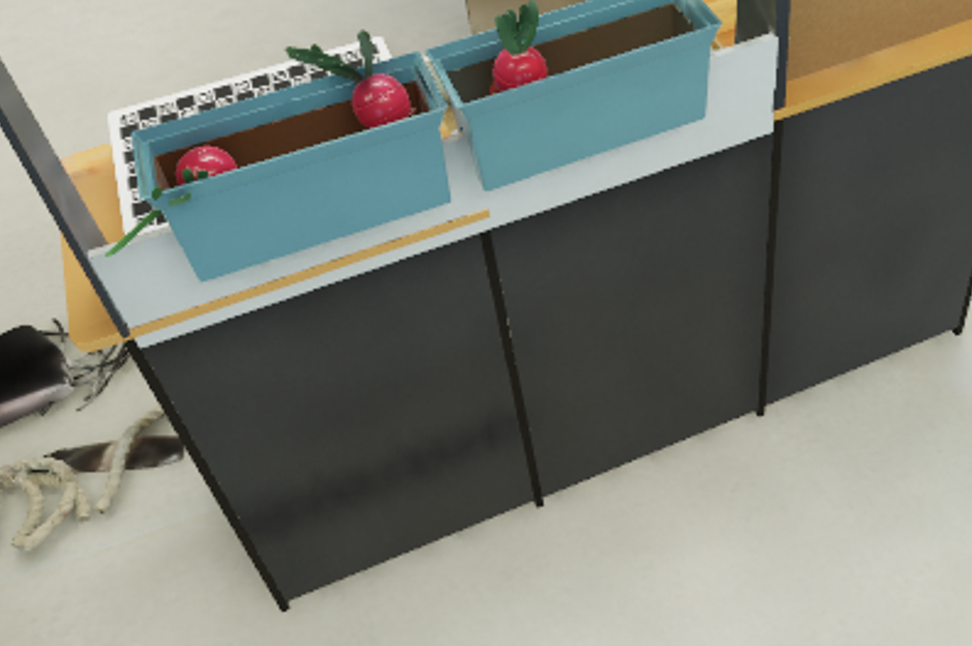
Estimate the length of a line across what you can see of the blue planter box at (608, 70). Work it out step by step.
True size ≈ 25.1 cm
Opposite edges: (455, 121), (714, 35)
Size in the image = √((714 − 455)² + (121 − 35)²) = 273 px
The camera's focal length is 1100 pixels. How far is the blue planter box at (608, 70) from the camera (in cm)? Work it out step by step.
Distance = focal length × true size / size in the image = 1100 × 25.1 / 273 = 101.1 cm
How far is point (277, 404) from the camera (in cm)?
116.1
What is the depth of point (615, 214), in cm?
118.3
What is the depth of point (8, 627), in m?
1.41
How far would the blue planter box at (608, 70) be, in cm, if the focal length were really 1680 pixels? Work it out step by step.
Distance = focal length × true size / size in the image = 1680 × 25.1 / 273 = 154.5 cm
